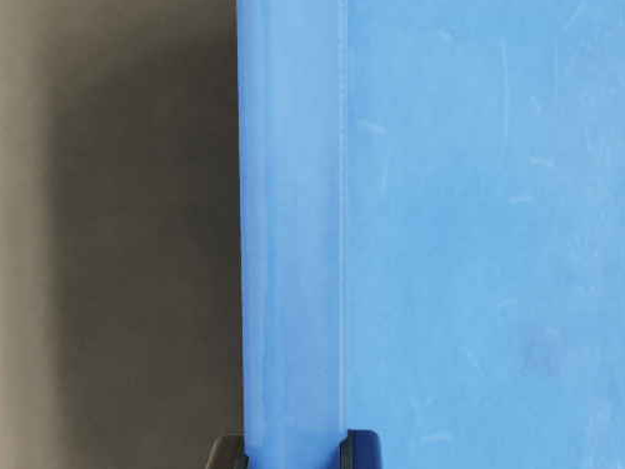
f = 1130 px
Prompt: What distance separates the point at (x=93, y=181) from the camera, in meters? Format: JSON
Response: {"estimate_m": 0.289}

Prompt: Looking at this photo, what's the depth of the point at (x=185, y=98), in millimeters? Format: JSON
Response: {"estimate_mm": 291}

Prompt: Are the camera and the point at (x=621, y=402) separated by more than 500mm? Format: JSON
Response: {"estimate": false}

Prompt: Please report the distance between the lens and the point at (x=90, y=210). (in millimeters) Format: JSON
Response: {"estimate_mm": 290}

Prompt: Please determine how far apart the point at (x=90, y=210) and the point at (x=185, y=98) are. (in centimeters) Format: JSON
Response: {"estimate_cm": 3.8}

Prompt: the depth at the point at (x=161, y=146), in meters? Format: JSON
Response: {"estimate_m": 0.291}

